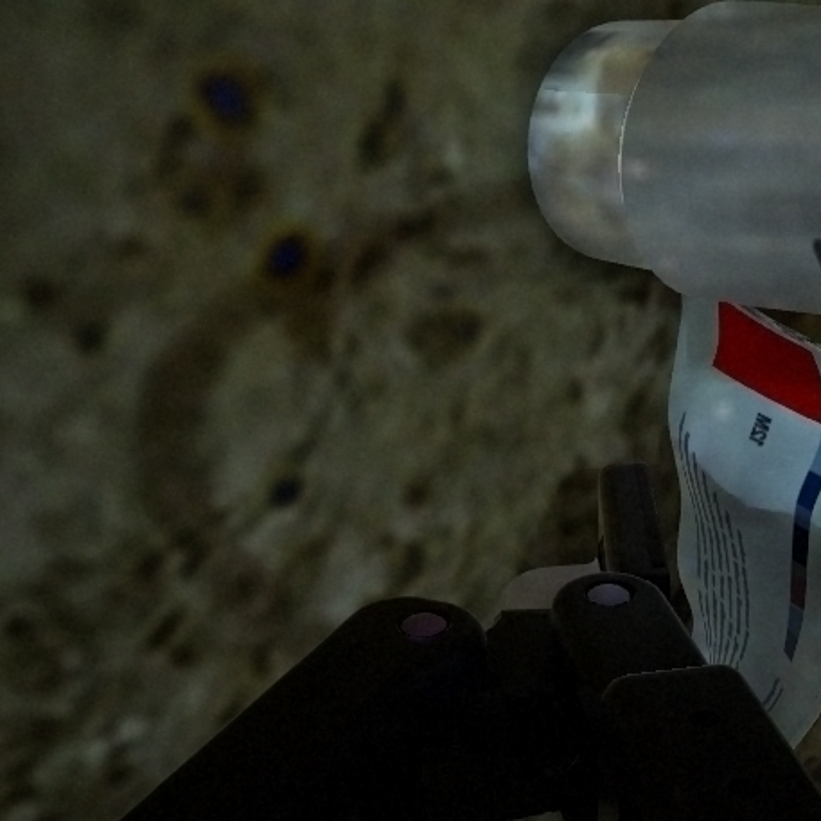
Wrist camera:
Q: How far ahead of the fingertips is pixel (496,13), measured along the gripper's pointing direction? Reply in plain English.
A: 0.7 inches or so.
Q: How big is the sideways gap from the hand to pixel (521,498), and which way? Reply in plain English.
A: Approximately 1.4 inches to the left.
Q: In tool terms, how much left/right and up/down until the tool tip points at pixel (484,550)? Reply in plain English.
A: 1.6 inches to the left and 0.4 inches down to line up with pixel (484,550).
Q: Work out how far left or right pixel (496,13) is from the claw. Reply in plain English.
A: Estimate: 1.5 inches to the left.
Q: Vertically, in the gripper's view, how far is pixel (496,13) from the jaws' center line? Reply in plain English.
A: Looks like 2.7 inches up.
